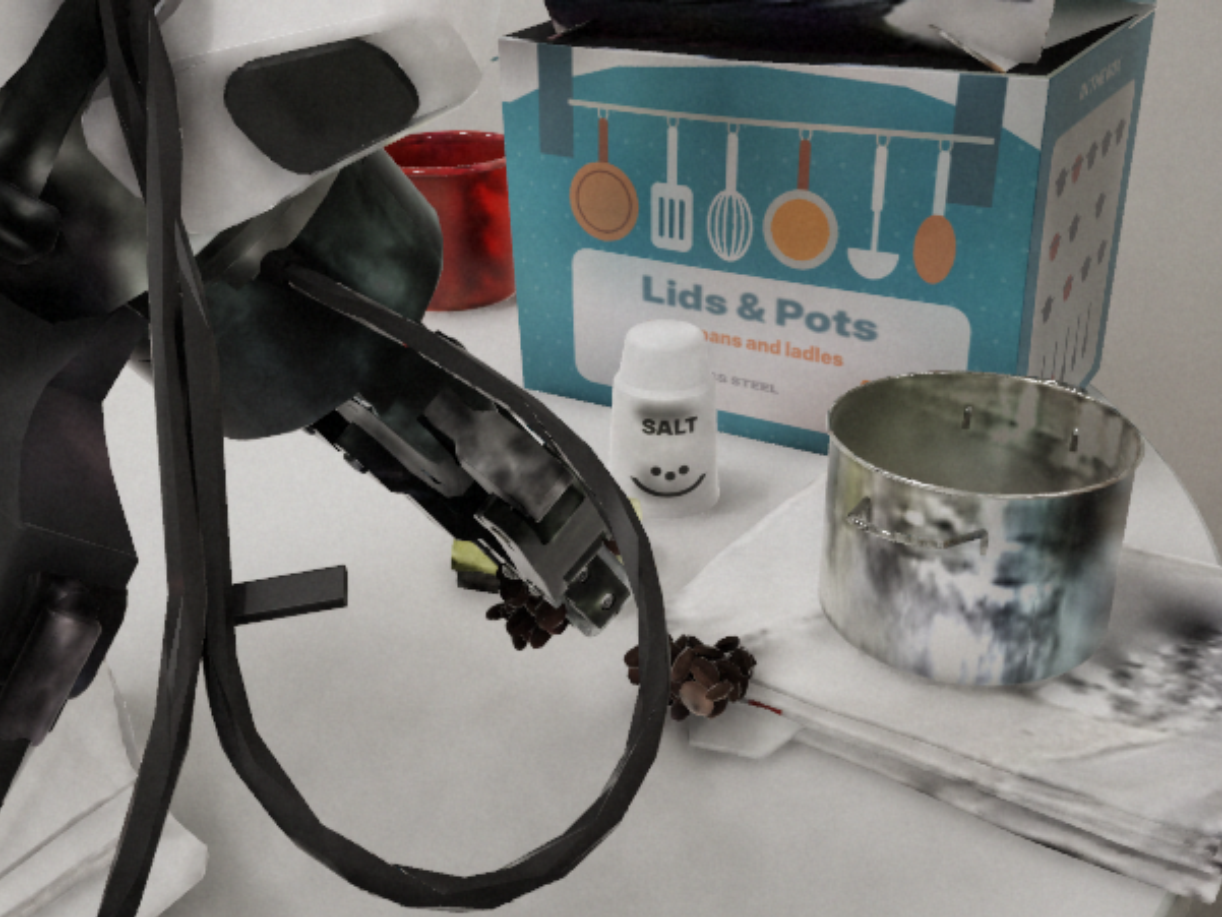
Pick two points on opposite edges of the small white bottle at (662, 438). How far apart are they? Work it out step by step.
True span ≈ 7.8 cm
Opposite edges: (658, 319), (665, 520)
Apparent span = sqrt((665 - 658)^2 + (520 - 319)^2) = 201 px
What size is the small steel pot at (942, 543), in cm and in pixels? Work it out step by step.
True span ≈ 8.7 cm
Opposite edges: (823, 520), (1124, 535)
Apparent span = sqrt((1124 - 823)^2 + (535 - 520)^2) = 301 px
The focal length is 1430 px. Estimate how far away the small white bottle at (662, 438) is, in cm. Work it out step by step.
Distance = focal length * true span / apparent span = 1430 * 7.8 / 201 = 55.5 cm
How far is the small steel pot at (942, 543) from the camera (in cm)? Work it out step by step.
Distance = focal length * true span / apparent span = 1430 * 8.7 / 301 = 41.3 cm
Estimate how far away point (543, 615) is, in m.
0.39
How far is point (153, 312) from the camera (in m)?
0.22
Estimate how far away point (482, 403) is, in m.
0.32
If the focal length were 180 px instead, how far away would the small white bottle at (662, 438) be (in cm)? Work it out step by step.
Distance = focal length * true span / apparent span = 180 * 7.8 / 201 = 7.0 cm
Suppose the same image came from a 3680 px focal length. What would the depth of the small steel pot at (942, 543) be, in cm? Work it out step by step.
Distance = focal length * true span / apparent span = 3680 * 8.7 / 301 = 106.4 cm
